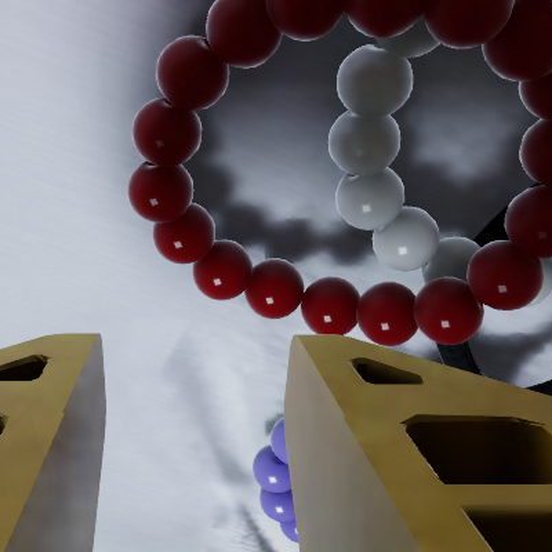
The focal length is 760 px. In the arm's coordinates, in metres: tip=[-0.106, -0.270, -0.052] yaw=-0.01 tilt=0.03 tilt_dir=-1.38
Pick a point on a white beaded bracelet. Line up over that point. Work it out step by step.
White beaded bracelet: pixel (381, 94)
Spot straight below the gripper: (185, 187)
Offset right in the picture ≈ 0.027 m
Offset up in the picture ≈ 0.015 m
Picture right, in the arm's axes = (cos(yaw), sin(yaw)) = (cos(-0.01), sin(-0.01)) = (1.000, -0.010)
Picture up, in the arm's axes = (-sin(yaw), cos(yaw)) = (0.010, 1.000)
Move = offset right × picture right + offset up × picture up = 0.027 × (1.000, -0.010) + 0.015 × (0.010, 1.000) = (0.027, 0.015) m
Goal = tip + move = (-0.106, -0.270) + (0.027, 0.015) = (-0.079, -0.255) m
Length of the move = √(0.027² + 0.015²) = 0.031 m
Lined up already (within 0.02 m)? 0.031 ≥ 0.02, so no
